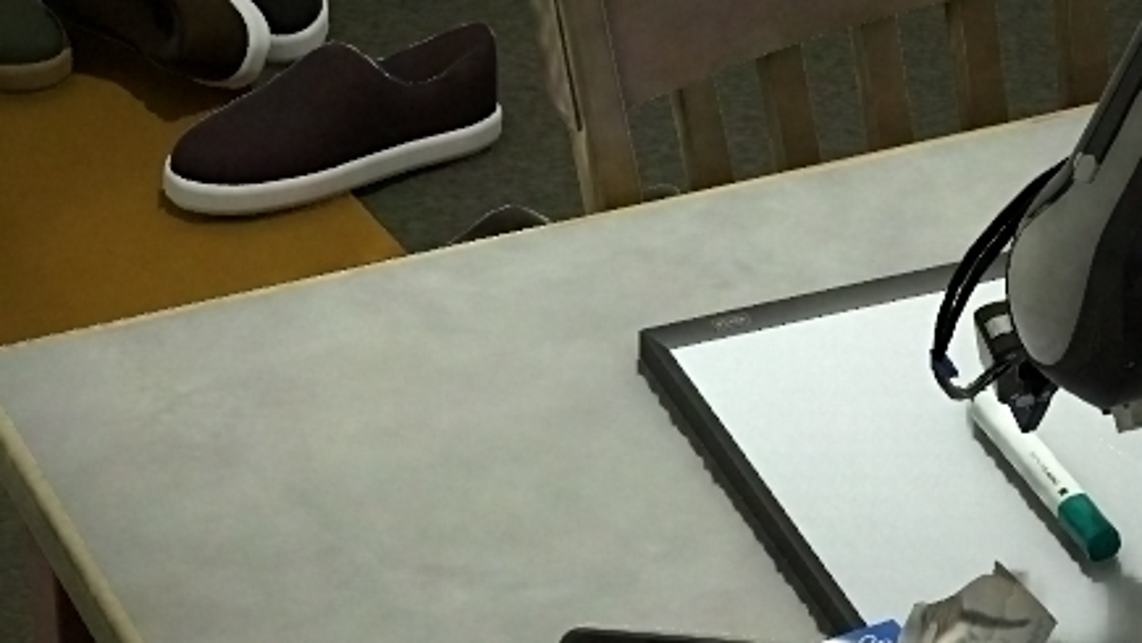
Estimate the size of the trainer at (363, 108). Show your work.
Actual size ≈ 28.3 cm
Endpoints: (163, 171), (498, 67)
Apparent size = √((498 − 163)² + (171 − 67)²) = 351 px
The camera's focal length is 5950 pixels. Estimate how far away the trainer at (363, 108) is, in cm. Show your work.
Depth = focal length × actual size / apparent size = 5950 × 28.3 / 351 = 479.7 cm
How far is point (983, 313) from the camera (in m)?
2.792
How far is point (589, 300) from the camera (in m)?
3.114
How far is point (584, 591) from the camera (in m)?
2.895
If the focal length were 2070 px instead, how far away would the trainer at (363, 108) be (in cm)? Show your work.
Depth = focal length × actual size / apparent size = 2070 × 28.3 / 351 = 166.9 cm
